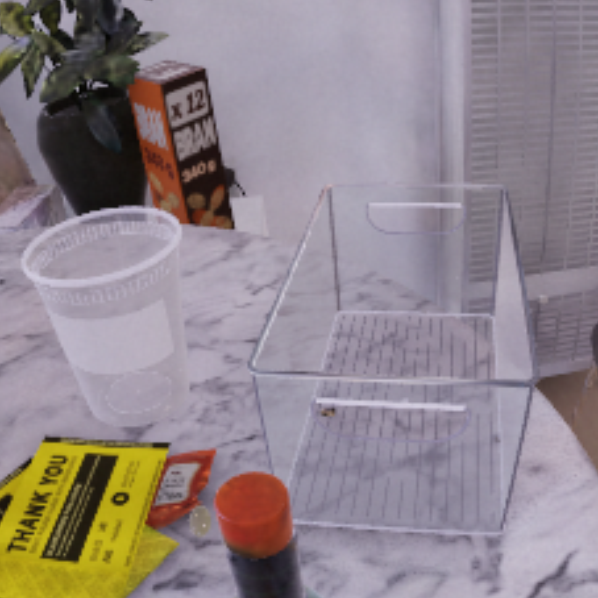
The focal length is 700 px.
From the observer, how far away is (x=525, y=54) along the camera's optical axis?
3.768 ft

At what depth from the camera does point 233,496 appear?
0.215m

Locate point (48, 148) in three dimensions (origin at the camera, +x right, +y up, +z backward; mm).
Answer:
(-352, 211, -920)

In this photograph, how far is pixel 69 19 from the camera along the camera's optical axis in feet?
3.833

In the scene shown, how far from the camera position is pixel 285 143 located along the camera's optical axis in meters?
1.346

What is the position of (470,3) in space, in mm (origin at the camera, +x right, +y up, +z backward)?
(295, 504, -1094)

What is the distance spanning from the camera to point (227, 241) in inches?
30.49

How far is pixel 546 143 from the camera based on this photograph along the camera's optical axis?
4.110ft

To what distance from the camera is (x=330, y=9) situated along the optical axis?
1.218 metres

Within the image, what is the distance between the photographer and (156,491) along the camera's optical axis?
1.482ft

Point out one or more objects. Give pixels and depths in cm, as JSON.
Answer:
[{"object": "clear plastic container", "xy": [457, 393], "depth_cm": 33.8}, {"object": "potted plant", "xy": [80, 130], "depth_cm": 88.7}, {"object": "translucent plastic tub", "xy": [138, 293], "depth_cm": 45.1}, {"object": "yellow printed packet", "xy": [67, 525], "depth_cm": 42.5}]
